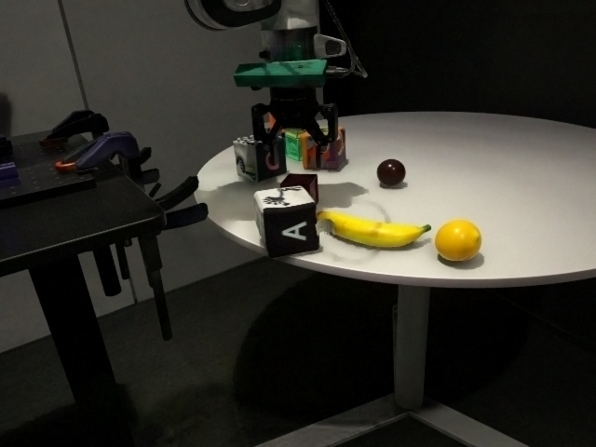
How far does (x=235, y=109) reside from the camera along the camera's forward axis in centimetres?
187.0

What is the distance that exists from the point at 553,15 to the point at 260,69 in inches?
42.02

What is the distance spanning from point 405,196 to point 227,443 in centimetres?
86.3

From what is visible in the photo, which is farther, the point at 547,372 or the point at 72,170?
the point at 547,372

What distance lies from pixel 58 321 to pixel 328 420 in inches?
32.18

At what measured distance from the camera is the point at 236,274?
81.42 inches

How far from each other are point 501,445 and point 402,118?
3.041ft

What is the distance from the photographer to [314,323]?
1.719 meters

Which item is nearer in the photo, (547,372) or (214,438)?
(214,438)

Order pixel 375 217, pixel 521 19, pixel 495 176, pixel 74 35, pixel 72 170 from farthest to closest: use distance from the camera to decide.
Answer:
pixel 74 35, pixel 521 19, pixel 495 176, pixel 375 217, pixel 72 170

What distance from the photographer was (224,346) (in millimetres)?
1633

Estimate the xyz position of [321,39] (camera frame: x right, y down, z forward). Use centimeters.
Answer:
(3.6, -28.0, 71.2)

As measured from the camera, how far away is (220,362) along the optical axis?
1562mm

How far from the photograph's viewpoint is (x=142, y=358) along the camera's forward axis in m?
1.603

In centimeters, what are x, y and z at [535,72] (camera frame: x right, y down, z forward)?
(71.0, -45.3, 140.3)

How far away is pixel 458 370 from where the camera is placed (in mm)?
1464

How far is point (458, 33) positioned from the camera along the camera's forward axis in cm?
159.2
